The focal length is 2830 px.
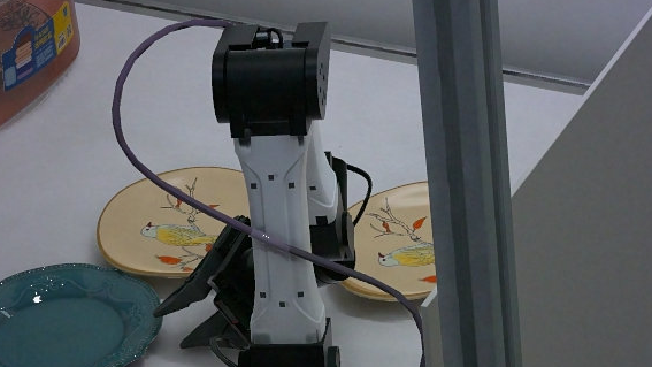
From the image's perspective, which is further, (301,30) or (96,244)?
(96,244)

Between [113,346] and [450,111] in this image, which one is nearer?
[450,111]

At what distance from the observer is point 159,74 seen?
3.247m

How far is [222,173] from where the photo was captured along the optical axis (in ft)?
9.869

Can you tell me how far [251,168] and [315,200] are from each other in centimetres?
16.1

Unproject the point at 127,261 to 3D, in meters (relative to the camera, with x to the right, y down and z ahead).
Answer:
(-0.203, 0.080, 2.887)

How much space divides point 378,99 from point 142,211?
331 mm

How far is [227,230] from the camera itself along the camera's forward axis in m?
2.763

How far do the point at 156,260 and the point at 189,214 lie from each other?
0.090 metres

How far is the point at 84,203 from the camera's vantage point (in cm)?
303.2

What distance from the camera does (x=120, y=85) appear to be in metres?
2.380

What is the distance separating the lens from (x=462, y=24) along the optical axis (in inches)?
67.06

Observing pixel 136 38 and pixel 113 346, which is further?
pixel 136 38

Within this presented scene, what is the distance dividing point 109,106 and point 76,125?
5.1cm

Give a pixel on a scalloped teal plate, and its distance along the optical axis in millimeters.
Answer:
(6,343), 2815 millimeters

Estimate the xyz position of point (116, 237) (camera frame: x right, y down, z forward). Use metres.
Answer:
(-0.217, 0.056, 2.934)

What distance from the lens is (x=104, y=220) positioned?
9.659 ft

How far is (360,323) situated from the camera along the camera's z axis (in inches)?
110.19
